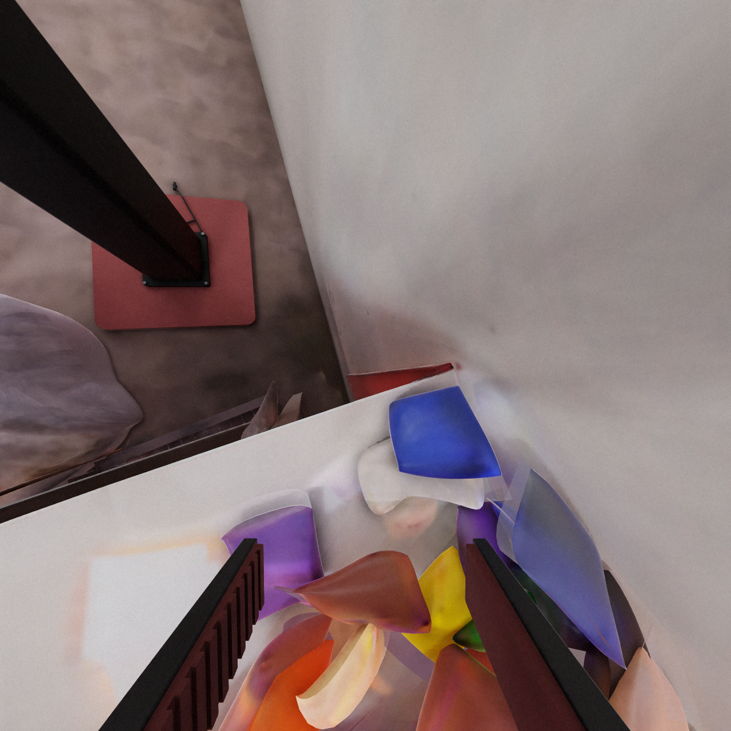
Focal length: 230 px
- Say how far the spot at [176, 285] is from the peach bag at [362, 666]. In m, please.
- About 1.009 m
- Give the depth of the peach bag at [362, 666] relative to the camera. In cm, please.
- About 10.8 cm
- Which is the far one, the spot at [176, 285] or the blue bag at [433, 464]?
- The spot at [176, 285]
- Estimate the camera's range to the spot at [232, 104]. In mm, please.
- About 891 mm
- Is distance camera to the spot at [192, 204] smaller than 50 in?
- Yep
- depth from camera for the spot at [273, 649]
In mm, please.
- About 109 mm
